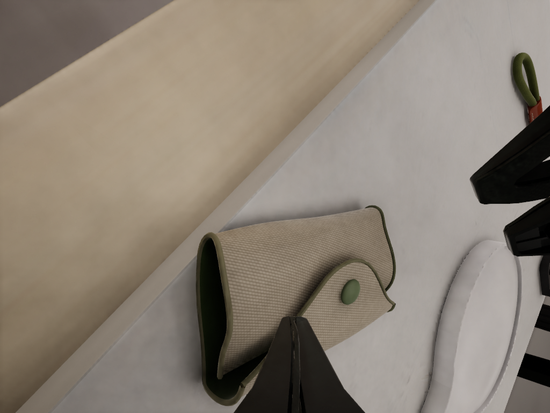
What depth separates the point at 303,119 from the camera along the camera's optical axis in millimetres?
186

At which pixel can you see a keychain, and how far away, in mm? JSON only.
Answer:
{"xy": [528, 94], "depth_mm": 338}

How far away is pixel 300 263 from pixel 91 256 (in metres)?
0.080

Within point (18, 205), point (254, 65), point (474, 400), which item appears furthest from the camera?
point (474, 400)

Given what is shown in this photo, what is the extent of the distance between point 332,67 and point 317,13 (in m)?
0.029

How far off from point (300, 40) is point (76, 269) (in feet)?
0.500

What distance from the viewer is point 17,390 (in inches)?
4.57

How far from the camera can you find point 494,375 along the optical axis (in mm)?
355

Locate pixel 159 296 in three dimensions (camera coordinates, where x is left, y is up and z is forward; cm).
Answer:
(4.3, -3.3, 12.5)

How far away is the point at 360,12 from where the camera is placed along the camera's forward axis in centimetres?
20.6

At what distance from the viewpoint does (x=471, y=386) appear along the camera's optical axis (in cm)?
31.3

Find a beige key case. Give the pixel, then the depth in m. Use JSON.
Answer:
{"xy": [348, 274], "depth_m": 0.147}

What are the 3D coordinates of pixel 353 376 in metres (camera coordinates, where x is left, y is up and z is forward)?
(-0.049, -0.107, 0.211)

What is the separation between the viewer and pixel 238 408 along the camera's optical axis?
0.057m

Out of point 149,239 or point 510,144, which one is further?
point 149,239

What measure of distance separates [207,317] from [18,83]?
66.7 centimetres

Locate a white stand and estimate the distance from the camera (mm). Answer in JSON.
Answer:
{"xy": [477, 334], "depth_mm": 307}

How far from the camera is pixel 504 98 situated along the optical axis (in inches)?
12.63

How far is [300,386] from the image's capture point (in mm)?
63

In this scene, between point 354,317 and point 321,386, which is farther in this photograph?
point 354,317
